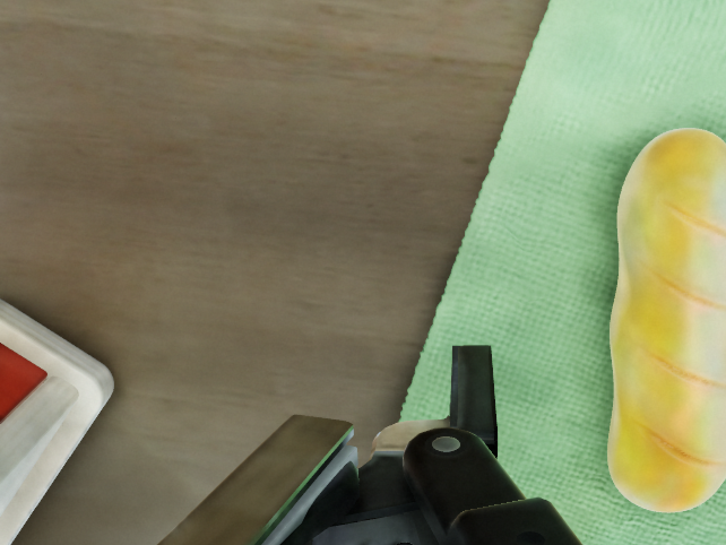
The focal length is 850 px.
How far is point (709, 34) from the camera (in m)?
0.196
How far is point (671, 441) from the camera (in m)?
0.209
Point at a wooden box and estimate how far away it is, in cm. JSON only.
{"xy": [51, 440], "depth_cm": 23.6}
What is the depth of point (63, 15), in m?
0.203
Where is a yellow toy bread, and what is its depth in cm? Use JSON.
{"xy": [666, 378], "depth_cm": 20.0}
